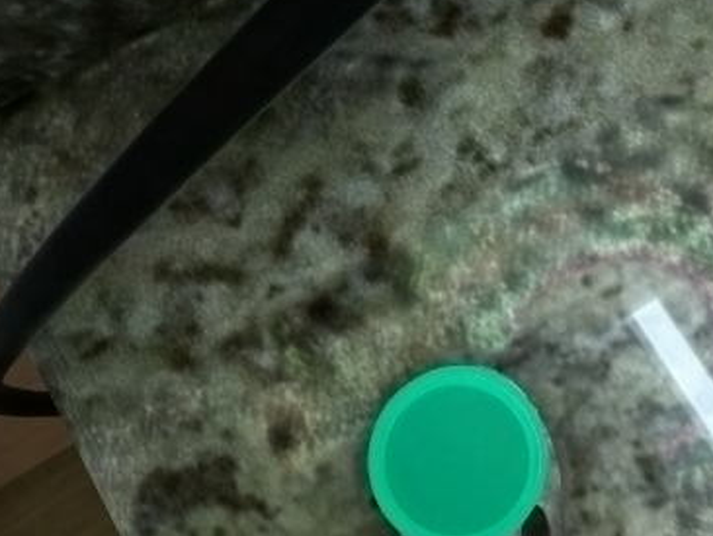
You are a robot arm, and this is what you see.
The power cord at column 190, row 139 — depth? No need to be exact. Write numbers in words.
six centimetres
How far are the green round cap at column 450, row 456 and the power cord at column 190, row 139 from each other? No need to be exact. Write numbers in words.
six centimetres
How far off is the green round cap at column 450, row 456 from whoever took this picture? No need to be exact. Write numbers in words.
eight centimetres
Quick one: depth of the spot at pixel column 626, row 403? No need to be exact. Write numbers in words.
nine centimetres
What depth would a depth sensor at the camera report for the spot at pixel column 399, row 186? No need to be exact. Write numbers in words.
eleven centimetres
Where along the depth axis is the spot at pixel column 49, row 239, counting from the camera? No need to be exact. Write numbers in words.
eight centimetres
